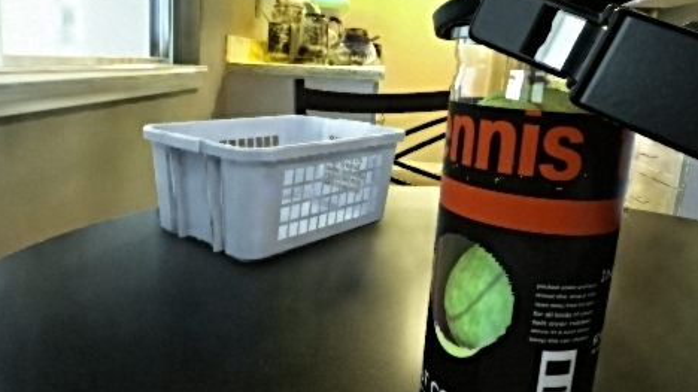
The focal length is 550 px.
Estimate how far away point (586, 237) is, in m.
0.20
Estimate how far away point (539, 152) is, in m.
0.20
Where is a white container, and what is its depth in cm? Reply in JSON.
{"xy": [219, 188], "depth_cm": 54.9}
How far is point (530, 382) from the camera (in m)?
0.21
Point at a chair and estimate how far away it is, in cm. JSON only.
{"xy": [431, 102], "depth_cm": 142.9}
